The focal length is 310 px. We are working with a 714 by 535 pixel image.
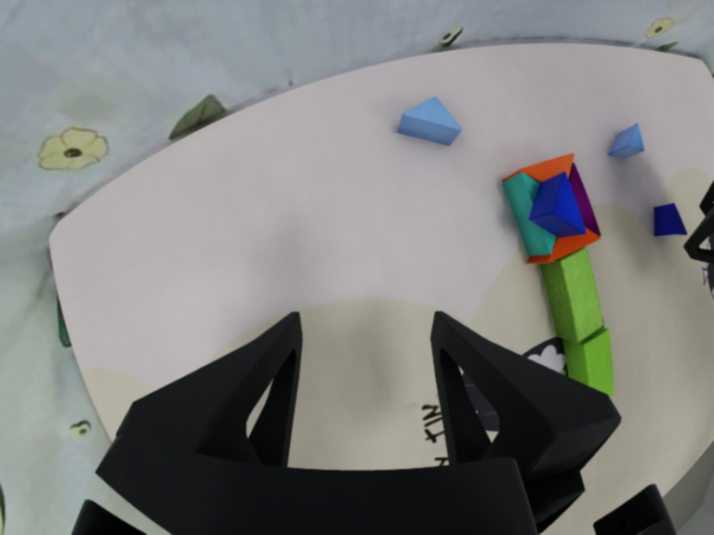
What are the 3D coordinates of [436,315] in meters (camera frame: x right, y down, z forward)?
(0.030, 0.018, 0.113)

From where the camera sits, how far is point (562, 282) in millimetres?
174

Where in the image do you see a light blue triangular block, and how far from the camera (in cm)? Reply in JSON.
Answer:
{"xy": [414, 123], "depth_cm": 17.9}

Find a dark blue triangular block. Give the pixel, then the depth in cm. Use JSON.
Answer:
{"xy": [565, 221], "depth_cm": 14.2}

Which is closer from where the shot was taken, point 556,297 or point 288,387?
point 288,387

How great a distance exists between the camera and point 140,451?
1.42 inches

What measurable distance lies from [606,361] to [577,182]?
0.133 m

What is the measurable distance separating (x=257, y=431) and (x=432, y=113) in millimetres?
187

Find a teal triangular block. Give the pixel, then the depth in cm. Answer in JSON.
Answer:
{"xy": [520, 200], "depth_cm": 18.3}

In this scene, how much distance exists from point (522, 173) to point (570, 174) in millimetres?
43

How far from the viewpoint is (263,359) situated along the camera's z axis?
73 millimetres

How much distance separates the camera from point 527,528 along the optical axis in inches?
1.05

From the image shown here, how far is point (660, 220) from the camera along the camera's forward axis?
0.190 metres

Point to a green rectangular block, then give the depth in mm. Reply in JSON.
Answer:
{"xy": [573, 279], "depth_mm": 171}

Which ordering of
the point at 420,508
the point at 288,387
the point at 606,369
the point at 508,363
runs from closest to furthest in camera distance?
1. the point at 420,508
2. the point at 508,363
3. the point at 288,387
4. the point at 606,369

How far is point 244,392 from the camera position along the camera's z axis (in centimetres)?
6.0

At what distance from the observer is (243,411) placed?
58 mm

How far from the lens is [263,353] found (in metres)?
0.075

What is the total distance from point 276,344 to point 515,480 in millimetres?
68

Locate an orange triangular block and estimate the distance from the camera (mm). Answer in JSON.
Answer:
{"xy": [546, 169], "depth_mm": 171}

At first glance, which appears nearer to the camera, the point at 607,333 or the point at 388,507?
the point at 388,507

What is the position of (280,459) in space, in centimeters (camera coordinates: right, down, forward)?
(-2.4, 6.1, 8.3)
